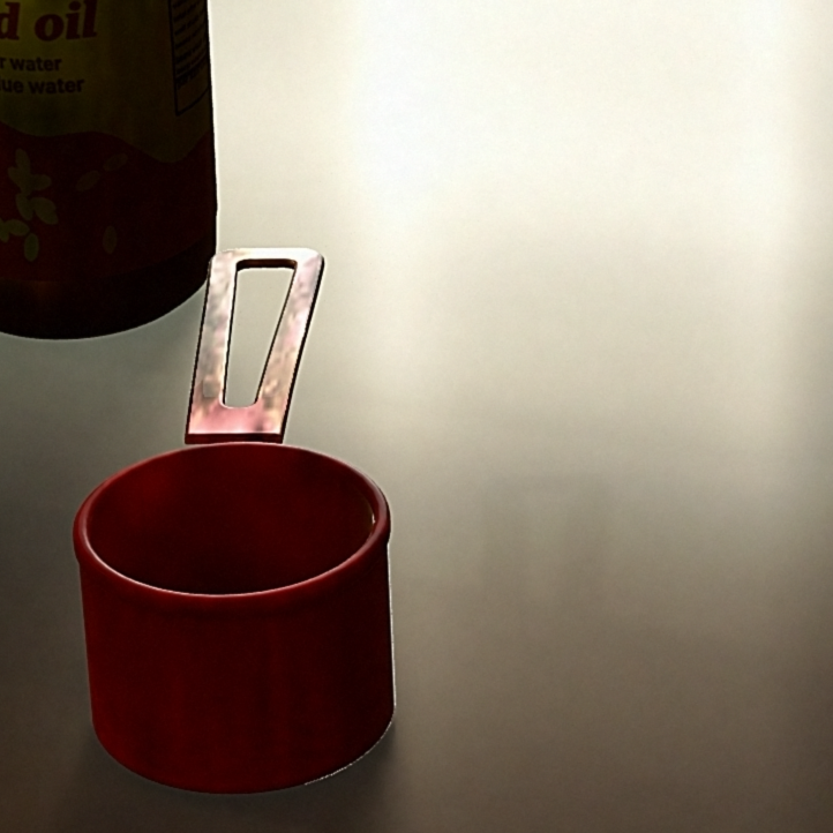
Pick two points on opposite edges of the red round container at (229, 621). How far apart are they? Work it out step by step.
Actual size ≈ 5.0 cm
Edge pixels: (72, 539), (388, 505)
Size in pixels = √((388 − 72)² + (539 − 505)²) = 318 px
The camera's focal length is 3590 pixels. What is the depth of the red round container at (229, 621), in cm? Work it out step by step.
Distance = focal length × actual size ÷ size in pixels = 3590 × 5.0 ÷ 318 = 56.4 cm
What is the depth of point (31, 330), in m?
0.70
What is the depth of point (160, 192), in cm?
68.8
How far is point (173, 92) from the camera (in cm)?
68.1
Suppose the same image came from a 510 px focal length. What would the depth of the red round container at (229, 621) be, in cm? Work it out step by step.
Distance = focal length × actual size ÷ size in pixels = 510 × 5.0 ÷ 318 = 8.0 cm
